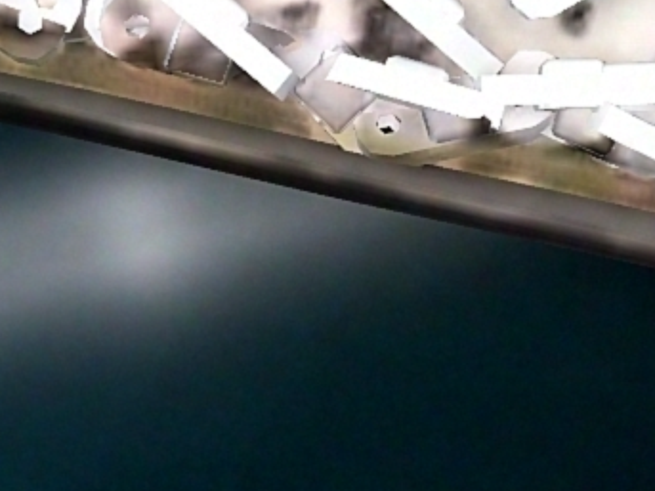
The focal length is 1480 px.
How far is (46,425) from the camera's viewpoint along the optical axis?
0.18 m

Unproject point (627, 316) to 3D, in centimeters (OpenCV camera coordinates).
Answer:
(3.7, 0.9, 18.1)

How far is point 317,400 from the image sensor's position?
18.2 cm

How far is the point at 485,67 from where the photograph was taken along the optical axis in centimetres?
15.3

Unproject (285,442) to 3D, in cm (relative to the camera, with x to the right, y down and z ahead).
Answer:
(-0.5, 2.4, 18.2)

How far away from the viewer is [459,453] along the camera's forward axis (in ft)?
0.60

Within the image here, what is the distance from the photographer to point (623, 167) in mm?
155

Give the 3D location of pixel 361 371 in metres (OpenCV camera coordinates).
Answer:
(0.004, 0.015, 0.181)

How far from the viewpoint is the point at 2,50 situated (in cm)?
15.3

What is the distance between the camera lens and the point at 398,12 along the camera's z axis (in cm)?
15.0

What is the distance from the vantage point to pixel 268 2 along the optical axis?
154 mm

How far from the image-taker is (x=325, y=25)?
6.10 inches

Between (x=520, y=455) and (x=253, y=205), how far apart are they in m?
0.04
